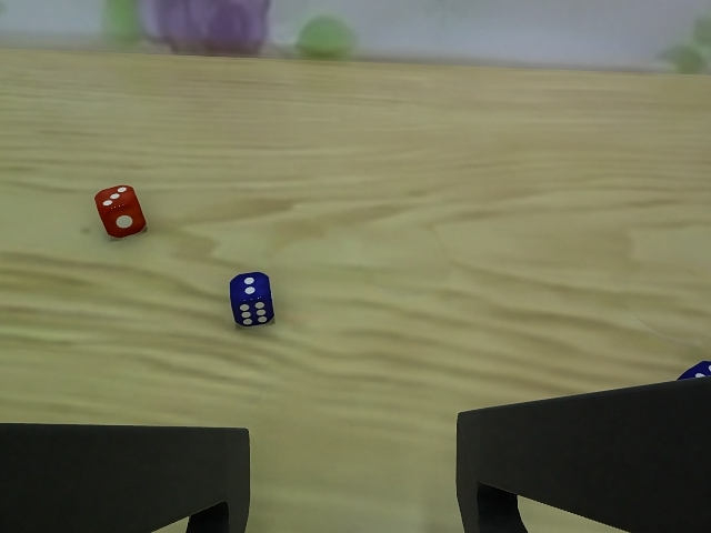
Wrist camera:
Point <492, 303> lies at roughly 16.5 cm from the camera.
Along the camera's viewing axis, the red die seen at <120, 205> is 18.1 cm out.
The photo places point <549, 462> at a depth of 4.9 cm.
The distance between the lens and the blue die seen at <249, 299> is 15.0 cm.
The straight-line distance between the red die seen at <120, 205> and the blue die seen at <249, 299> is 6.8 cm.
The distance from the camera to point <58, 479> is 3.5 cm.
